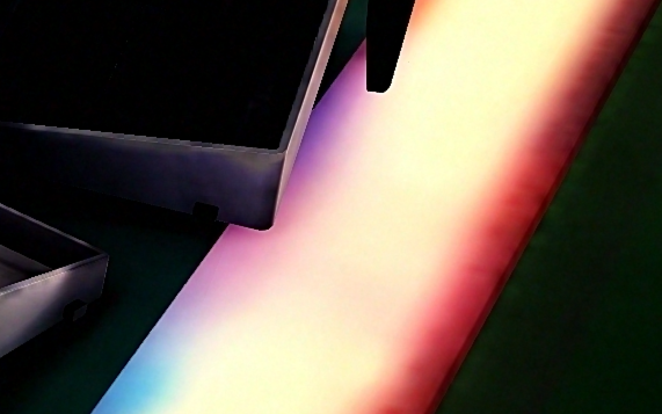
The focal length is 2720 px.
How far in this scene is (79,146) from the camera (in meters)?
0.445

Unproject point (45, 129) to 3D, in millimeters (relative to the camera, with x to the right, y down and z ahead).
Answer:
(-47, -13, 445)

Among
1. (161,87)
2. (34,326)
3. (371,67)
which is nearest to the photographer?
(34,326)

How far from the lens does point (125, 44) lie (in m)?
0.481

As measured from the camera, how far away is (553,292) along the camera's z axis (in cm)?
44.3

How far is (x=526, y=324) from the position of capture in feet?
1.428

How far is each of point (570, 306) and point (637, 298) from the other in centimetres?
1.1

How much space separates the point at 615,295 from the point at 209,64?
77 millimetres

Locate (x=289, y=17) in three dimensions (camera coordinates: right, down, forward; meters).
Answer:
(-0.008, -0.035, 0.499)

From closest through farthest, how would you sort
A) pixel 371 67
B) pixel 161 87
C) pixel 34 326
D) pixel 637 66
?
pixel 34 326 < pixel 371 67 < pixel 161 87 < pixel 637 66

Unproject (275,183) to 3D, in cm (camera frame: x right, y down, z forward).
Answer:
(-0.9, -0.4, 44.3)

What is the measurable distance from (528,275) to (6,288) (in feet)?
0.300

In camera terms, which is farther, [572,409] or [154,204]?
[154,204]

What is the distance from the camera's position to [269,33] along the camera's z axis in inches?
19.46

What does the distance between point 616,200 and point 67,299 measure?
102mm

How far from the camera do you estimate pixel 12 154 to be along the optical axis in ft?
1.472

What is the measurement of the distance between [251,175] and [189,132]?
0.088 ft

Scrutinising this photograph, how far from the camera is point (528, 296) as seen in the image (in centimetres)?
44.2

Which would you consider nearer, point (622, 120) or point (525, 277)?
point (525, 277)

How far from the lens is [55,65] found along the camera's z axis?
47.5 centimetres

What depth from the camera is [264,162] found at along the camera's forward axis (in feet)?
1.446

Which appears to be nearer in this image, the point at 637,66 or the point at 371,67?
the point at 371,67

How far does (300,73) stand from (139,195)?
5.0cm
